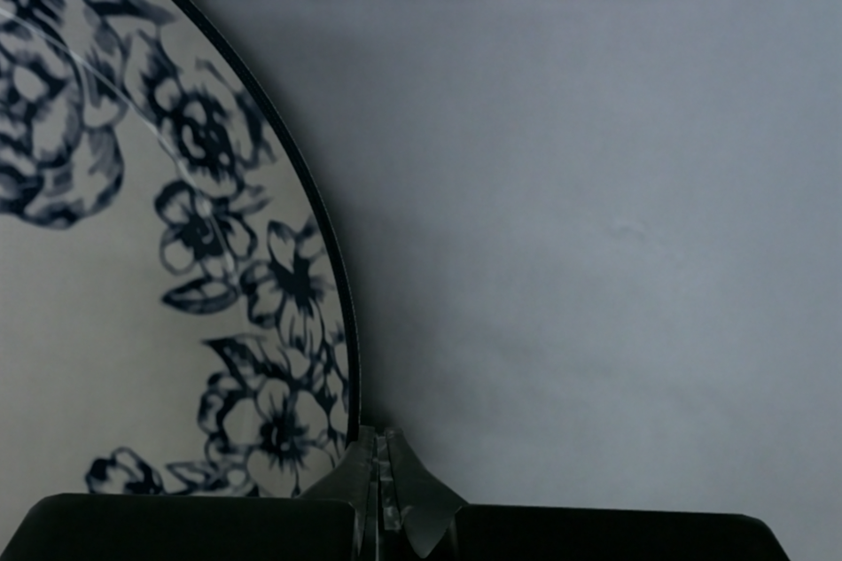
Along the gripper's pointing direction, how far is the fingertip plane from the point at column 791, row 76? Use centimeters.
5.3 centimeters
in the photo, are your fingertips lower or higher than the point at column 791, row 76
Lower
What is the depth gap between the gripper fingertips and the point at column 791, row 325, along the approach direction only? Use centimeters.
2.0 centimeters
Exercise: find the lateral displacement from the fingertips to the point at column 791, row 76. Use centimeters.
Right by 9.6 centimeters
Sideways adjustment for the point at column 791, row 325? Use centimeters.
Right by 10.5 centimeters
